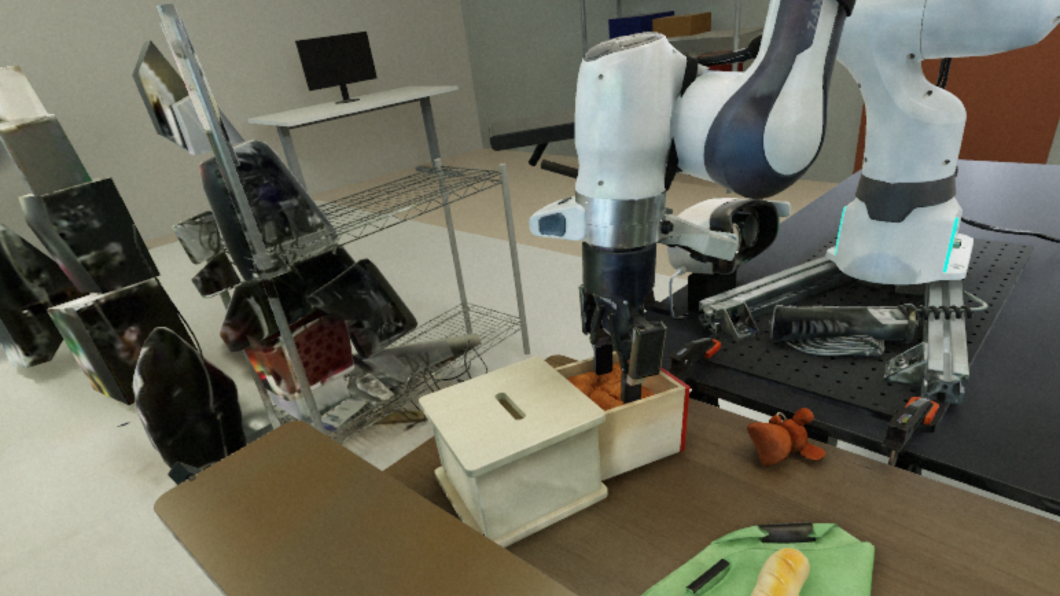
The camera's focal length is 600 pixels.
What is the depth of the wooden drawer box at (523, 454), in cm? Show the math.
Real span ≈ 18.0 cm
Edge pixels: (493, 370), (549, 525)
Span in the image = √((549 - 493)² + (525 - 370)²) = 165 px
Depth = focal length × real span / span in the image = 600 × 18.0 / 165 = 65.5 cm
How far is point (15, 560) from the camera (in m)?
1.678
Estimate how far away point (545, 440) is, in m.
0.571
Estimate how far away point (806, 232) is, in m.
1.214
